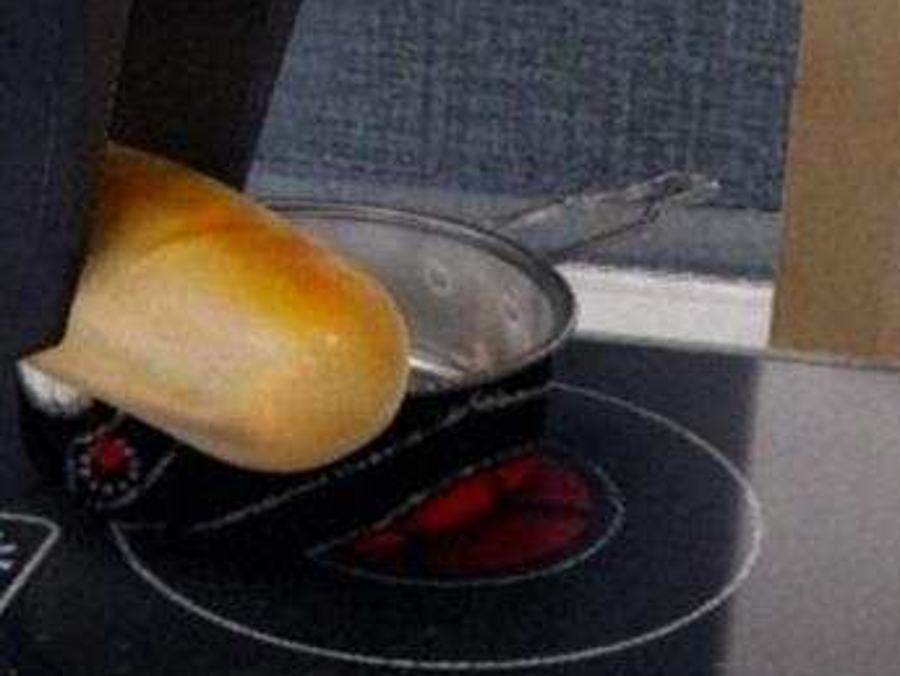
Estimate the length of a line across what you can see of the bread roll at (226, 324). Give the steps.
True span ~ 4.2 cm
Edges: (87, 256), (399, 409)
Span in pixels = sqrt((399 - 87)**2 + (409 - 256)**2) = 347 px
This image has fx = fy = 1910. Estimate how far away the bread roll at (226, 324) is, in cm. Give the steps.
Depth = focal length * true span / span in pixels = 1910 * 4.2 / 347 = 23.1 cm
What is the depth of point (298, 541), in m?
0.295
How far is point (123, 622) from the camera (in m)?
0.278
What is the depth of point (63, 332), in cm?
23.1
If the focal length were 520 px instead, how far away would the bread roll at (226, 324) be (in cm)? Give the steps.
Depth = focal length * true span / span in pixels = 520 * 4.2 / 347 = 6.3 cm
